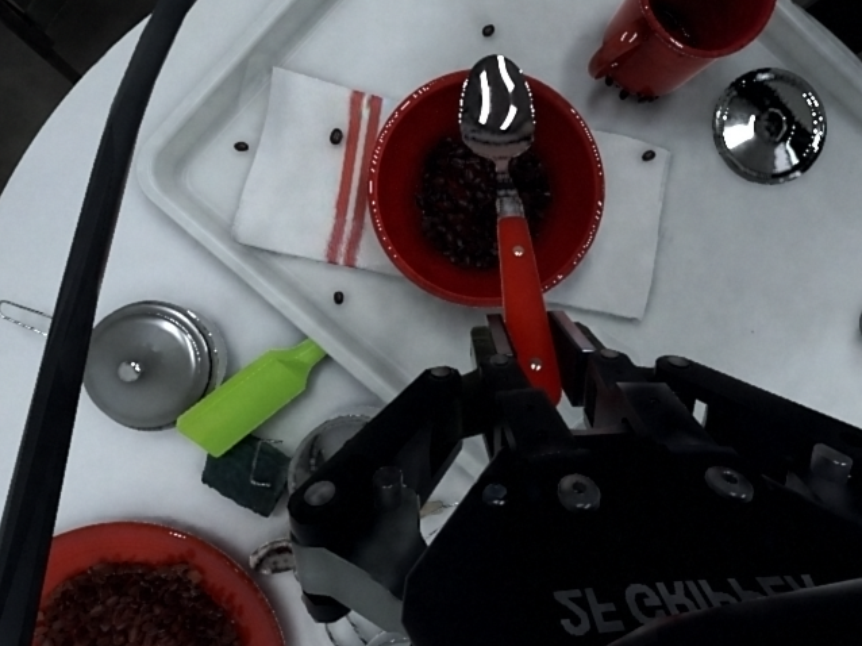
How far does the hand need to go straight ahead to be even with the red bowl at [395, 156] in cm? 15.8 centimeters.
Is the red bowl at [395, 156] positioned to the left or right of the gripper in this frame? Left.
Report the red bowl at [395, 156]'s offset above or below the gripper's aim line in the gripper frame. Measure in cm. Up 7.0 centimeters.
